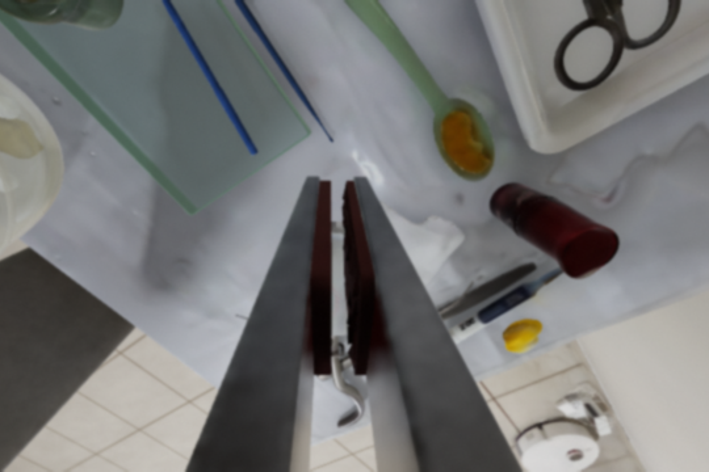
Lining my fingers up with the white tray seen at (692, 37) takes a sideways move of 0.153 metres to the right.
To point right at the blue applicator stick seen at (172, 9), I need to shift 0.064 metres to the left and 0.058 metres up.
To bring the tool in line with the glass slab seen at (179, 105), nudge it left.
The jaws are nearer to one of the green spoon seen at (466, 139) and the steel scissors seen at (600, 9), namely the green spoon.
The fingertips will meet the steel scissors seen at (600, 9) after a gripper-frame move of 0.109 metres to the right, 0.058 metres up and 0.072 metres forward.
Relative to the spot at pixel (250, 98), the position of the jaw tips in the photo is lower.
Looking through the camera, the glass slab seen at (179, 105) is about 0.132 metres away.
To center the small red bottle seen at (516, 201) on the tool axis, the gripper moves 0.087 metres to the right and 0.017 metres down.
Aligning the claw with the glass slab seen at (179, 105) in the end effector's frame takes 0.071 metres to the left and 0.023 metres up.
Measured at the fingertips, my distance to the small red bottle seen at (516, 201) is 0.102 metres.
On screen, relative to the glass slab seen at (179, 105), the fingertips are lower.
